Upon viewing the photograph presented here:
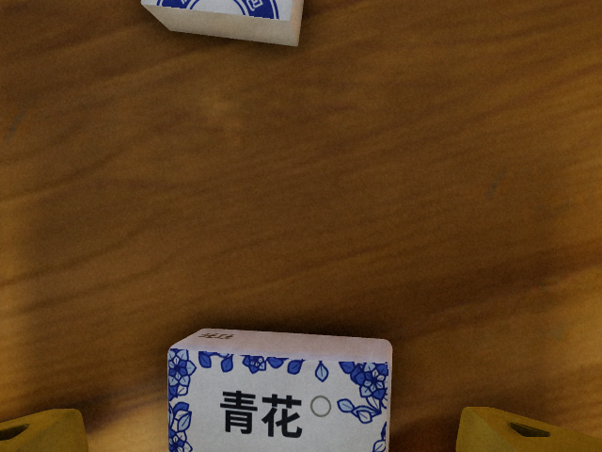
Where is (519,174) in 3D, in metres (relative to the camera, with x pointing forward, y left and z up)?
(0.100, -0.051, 0.012)

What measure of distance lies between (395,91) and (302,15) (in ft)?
0.088

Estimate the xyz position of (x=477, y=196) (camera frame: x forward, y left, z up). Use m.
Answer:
(0.101, -0.041, 0.007)

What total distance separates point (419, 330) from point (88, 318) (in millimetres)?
78

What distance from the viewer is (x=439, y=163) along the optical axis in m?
0.100

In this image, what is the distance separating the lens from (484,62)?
0.321 feet

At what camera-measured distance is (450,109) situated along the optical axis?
0.099 meters

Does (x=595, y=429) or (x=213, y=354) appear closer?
(x=213, y=354)

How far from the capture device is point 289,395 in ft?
0.264

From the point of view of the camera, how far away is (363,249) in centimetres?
10.1

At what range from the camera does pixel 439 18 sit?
0.097 meters

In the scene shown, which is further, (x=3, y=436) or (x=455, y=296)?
(x=455, y=296)

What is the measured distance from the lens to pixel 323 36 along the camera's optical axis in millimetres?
97

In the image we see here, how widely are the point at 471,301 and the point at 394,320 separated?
19 millimetres

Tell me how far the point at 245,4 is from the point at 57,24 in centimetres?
4.6

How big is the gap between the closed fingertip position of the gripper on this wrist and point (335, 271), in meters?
0.036

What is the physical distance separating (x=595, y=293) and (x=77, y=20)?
0.442 ft

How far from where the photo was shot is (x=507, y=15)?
9.7 centimetres

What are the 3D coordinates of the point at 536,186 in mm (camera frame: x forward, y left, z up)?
(101, -55, 9)

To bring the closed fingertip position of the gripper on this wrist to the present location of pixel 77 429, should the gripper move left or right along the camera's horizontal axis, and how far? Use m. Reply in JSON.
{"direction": "left", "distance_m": 0.039}

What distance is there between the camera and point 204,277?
0.102 m

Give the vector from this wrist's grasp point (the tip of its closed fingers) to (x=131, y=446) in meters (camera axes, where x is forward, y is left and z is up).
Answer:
(0.015, 0.035, -0.011)

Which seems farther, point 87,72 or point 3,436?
point 87,72
